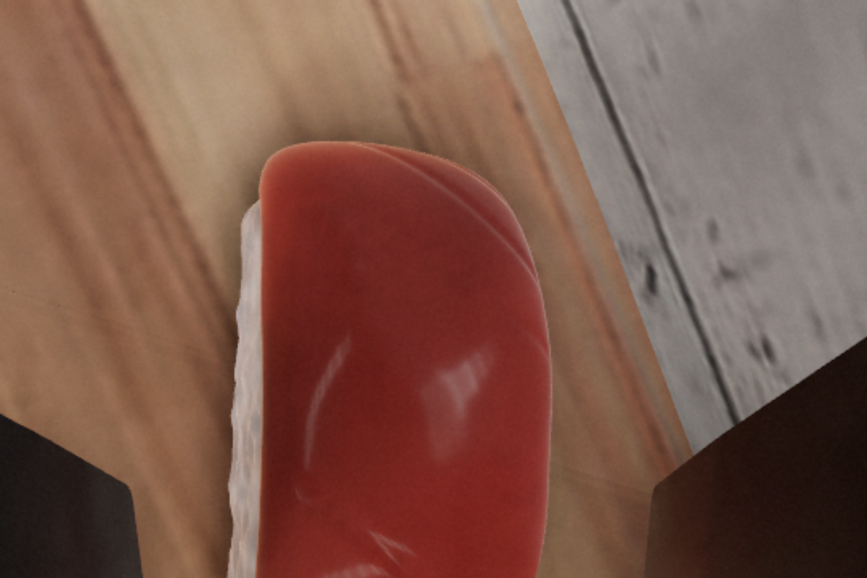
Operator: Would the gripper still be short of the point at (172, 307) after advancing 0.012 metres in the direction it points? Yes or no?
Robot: Yes.
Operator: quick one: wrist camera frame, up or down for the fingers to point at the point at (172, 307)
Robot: Up.
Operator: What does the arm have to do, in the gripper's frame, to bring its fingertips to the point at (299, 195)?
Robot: 0.009 metres left, 0.028 metres up, 0.015 metres forward.
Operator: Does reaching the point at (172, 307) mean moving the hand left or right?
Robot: Left.
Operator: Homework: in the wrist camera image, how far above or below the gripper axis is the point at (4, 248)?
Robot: 0.020 metres up.
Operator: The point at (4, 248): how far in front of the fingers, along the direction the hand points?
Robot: 0.022 metres.
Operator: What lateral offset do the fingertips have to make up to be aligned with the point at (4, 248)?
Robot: 0.042 metres left.
